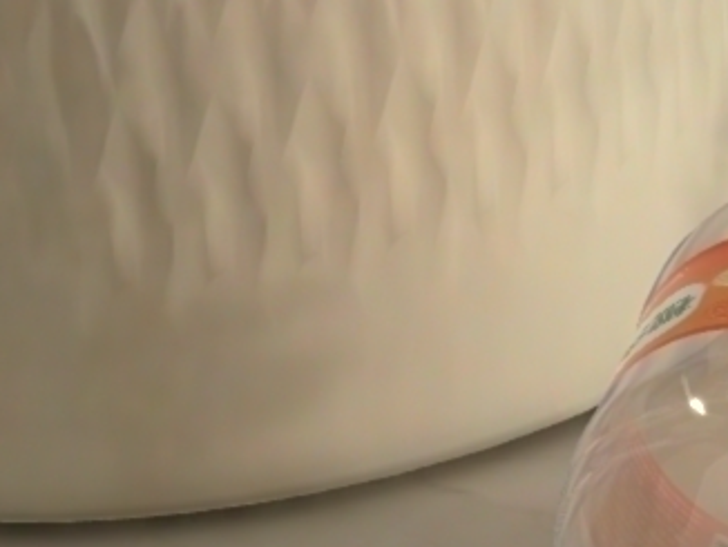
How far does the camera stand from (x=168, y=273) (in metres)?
0.78

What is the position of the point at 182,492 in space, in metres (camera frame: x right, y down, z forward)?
(-0.032, 0.038, 0.799)

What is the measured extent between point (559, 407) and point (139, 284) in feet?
0.27

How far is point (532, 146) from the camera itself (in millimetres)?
793

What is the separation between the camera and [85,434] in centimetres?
79.6

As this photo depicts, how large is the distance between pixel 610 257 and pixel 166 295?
0.270 ft

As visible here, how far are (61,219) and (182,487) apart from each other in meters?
0.05

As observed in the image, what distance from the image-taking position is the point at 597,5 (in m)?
0.80

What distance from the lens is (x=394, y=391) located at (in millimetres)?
797

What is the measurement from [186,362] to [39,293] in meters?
0.03

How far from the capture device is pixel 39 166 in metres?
0.78

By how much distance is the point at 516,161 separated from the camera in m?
0.79

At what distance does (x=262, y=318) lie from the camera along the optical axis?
2.579 ft

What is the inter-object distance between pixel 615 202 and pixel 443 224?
0.04 metres

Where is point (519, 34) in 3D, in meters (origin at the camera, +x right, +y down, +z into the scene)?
(0.027, -0.041, 0.785)

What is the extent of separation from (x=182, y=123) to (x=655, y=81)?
9.1 centimetres

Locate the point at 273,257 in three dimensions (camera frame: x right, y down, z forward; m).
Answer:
(-0.015, -0.003, 0.782)

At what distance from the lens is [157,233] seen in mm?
779
